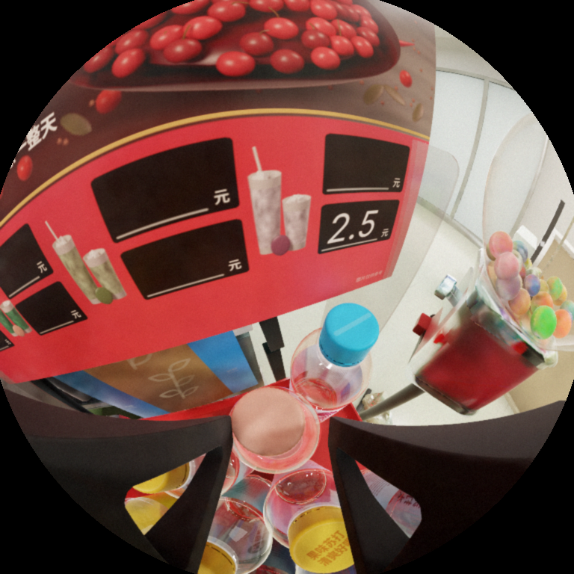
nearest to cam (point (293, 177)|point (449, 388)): point (293, 177)
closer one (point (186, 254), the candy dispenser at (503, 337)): point (186, 254)
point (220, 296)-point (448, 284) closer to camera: point (220, 296)
